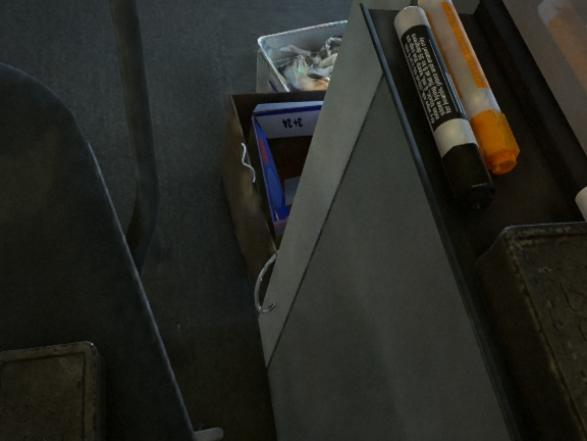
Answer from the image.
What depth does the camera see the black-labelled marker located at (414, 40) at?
286 mm

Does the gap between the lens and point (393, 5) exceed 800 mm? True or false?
False

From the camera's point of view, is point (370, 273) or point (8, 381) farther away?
Point (370, 273)

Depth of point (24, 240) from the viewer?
359 mm

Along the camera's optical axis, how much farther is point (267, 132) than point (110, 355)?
837 mm

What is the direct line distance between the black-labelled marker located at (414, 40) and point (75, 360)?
233 mm

